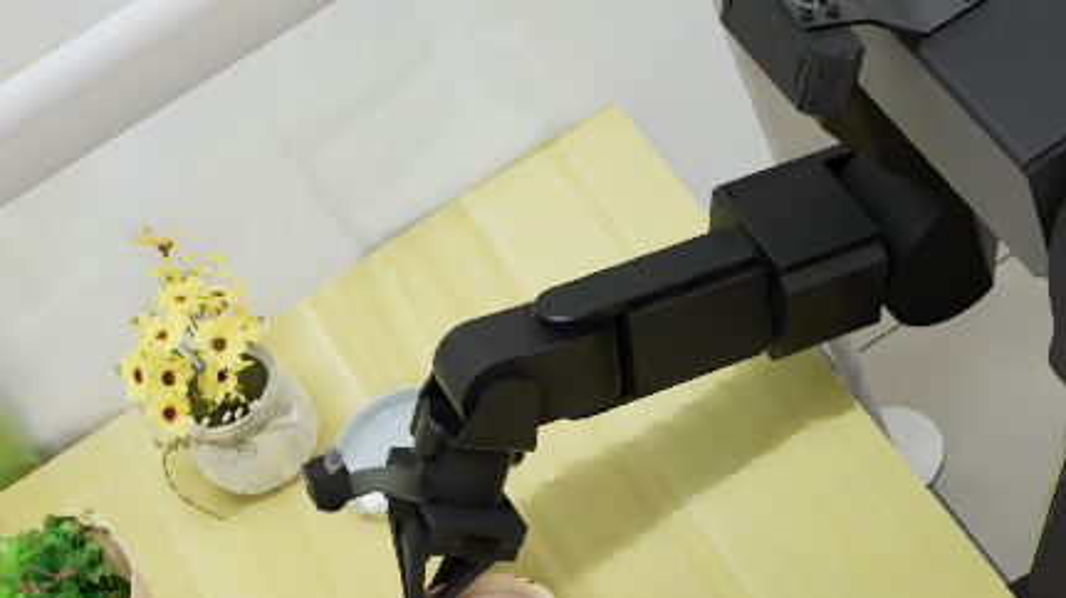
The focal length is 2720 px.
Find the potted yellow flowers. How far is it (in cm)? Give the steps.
Pixel: (251, 441)
Edge pixels: (146, 269), (267, 488)
Size in the image = √((267 - 146)² + (488 - 269)²) = 250 px
True size ≈ 18.1 cm
Depth = focal length × true size / size in the image = 2720 × 18.1 / 250 = 196.9 cm
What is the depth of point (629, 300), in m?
1.71
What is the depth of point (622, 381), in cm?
176.0
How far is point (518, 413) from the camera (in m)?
1.70
